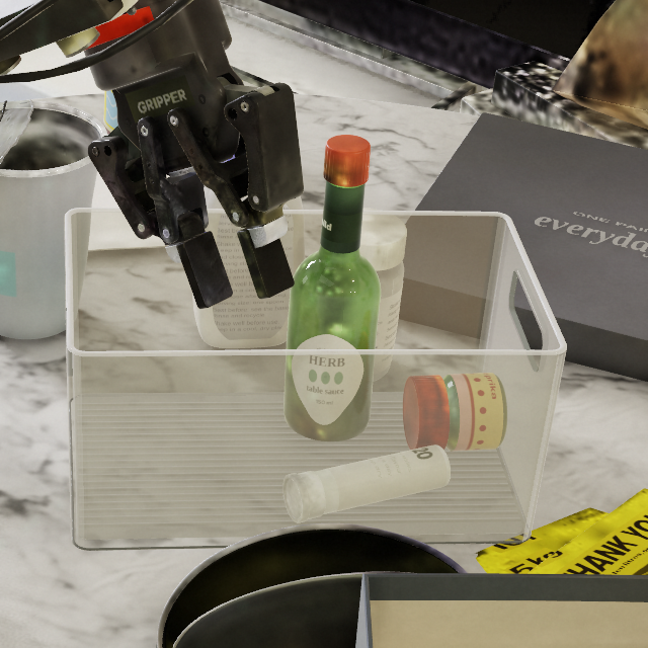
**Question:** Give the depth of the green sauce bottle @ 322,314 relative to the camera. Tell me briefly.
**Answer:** About 3.4 ft from the camera.

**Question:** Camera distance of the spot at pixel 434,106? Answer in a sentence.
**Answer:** That's 5.9 ft.

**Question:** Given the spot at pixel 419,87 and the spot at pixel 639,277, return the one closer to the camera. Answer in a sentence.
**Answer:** The nearer one is the spot at pixel 639,277.

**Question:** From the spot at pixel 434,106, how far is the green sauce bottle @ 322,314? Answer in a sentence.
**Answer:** They're about 2.6 ft apart.

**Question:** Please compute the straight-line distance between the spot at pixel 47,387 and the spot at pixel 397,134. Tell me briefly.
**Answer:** Roughly 1.4 ft in a straight line.

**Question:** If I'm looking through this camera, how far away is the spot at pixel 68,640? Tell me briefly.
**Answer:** Around 3.0 ft.

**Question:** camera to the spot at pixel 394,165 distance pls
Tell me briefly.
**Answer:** Roughly 4.6 ft from the viewpoint.

